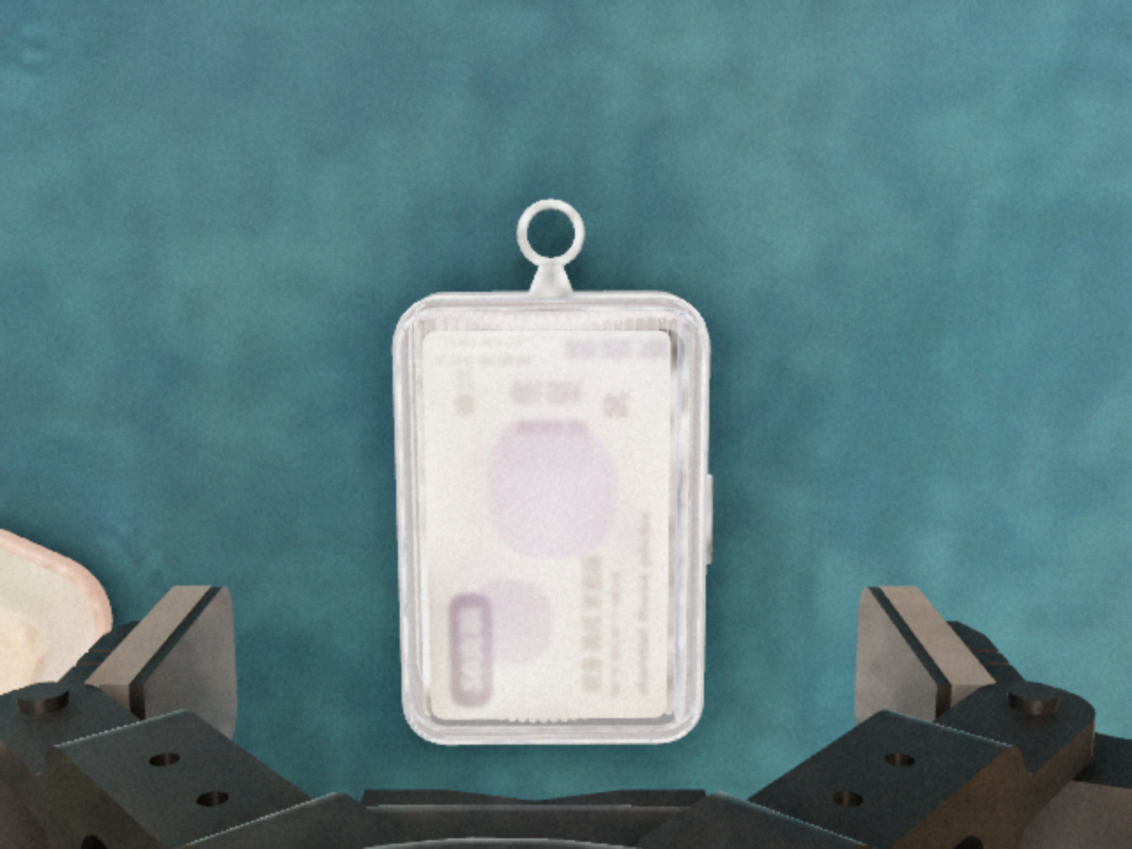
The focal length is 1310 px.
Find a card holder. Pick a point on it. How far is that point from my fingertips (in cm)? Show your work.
Where the fingertips would meet: at (545, 638), depth: about 18.5 cm
Card holder: at (568, 524), depth: about 24.6 cm
Ahead = object depth - fingertip depth = 24.6 - 18.5 = 6.1 cm
Right of the fingertips: about 0.3 cm
Down from the fingertips: about -1.1 cm
Distance = sqrt(ahead^2 + right^2 + down^2) = sqrt(6.1^2 + 0.3^2 + (-1.1)^2) = 6.2 cm
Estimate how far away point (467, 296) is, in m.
0.247
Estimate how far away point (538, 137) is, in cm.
25.8
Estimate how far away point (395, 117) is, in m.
0.257
